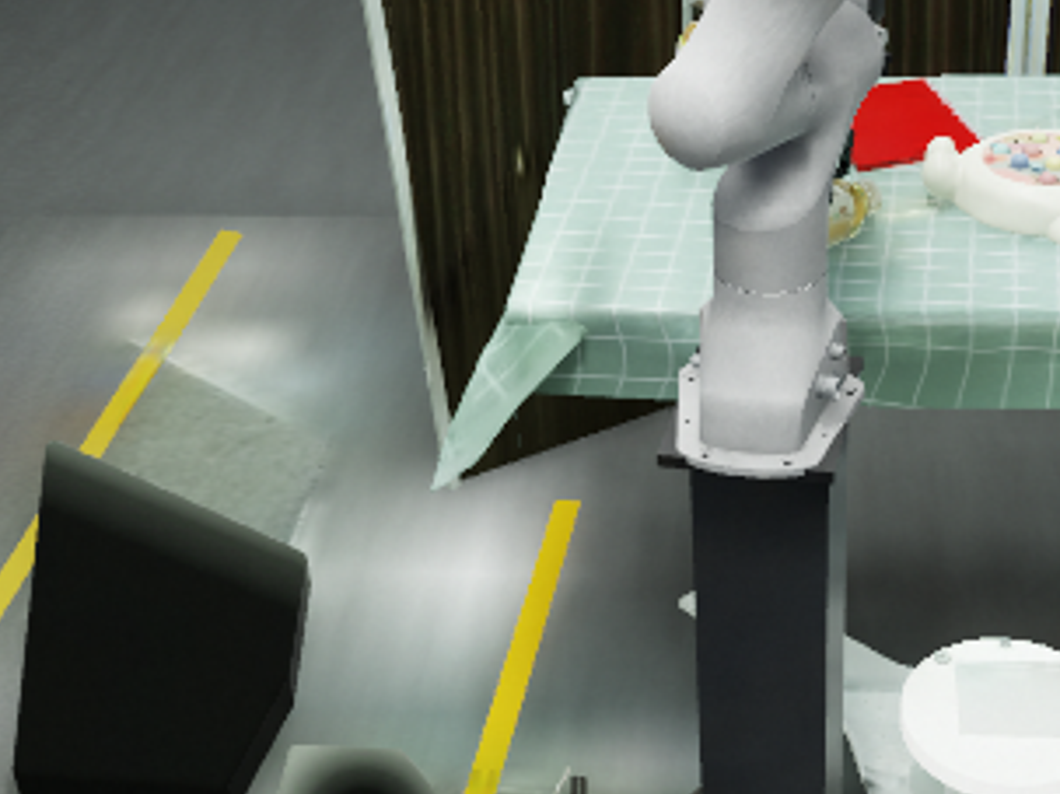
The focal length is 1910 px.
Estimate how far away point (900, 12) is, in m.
2.866
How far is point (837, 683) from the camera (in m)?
2.143
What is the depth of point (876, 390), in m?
2.085
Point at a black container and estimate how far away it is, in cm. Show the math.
Pixel: (113, 690)
Edges: (28, 622), (300, 650)
Apparent size = √((300 - 28)² + (650 - 622)²) = 273 px
Real size ≈ 39.4 cm
Depth = focal length × real size / apparent size = 1910 × 39.4 / 273 = 275.7 cm
